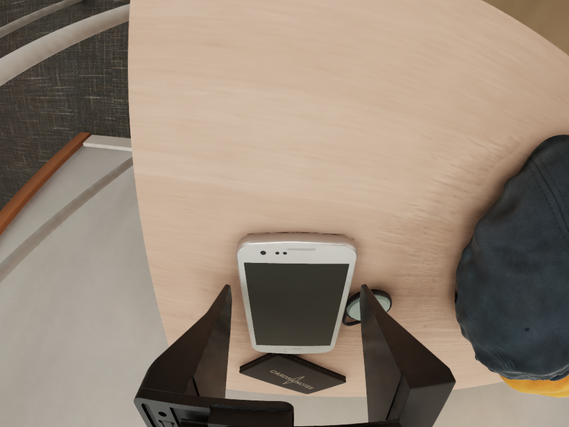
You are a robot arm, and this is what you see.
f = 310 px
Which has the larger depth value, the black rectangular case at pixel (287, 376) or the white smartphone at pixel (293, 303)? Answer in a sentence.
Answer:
The black rectangular case is the farther one.
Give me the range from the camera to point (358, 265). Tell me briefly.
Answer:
Roughly 18.3 centimetres.
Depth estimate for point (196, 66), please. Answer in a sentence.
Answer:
It's about 11.3 centimetres away.
